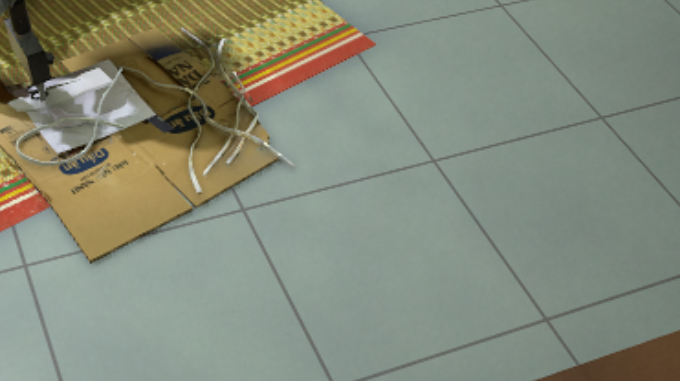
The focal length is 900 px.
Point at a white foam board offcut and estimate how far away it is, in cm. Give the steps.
Location: (101, 81)
Edges: (16, 111), (106, 74)
Size in pixels = √((106 − 16)² + (111 − 74)²) = 97 px
True size ≈ 24.9 cm
Distance from the camera = focal length × true size ÷ size in pixels = 900 × 24.9 ÷ 97 = 231.0 cm
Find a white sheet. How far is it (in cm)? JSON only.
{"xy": [121, 94], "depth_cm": 224.7}
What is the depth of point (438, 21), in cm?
253.7
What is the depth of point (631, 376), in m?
1.321
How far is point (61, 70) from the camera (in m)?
2.302
